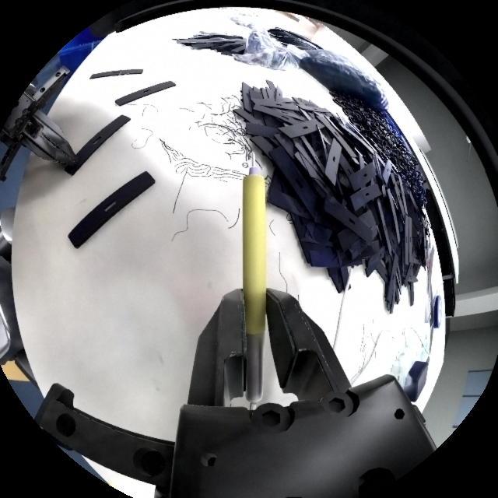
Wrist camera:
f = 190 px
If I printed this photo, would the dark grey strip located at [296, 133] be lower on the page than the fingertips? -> no
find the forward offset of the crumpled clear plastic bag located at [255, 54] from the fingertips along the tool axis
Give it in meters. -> about 0.277 m
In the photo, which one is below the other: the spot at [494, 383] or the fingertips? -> the spot at [494, 383]
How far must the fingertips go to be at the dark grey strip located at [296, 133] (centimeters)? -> about 21.0 cm
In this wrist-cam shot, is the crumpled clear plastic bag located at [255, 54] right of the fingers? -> yes
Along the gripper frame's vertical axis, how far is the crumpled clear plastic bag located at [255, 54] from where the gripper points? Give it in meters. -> 0.344 m up
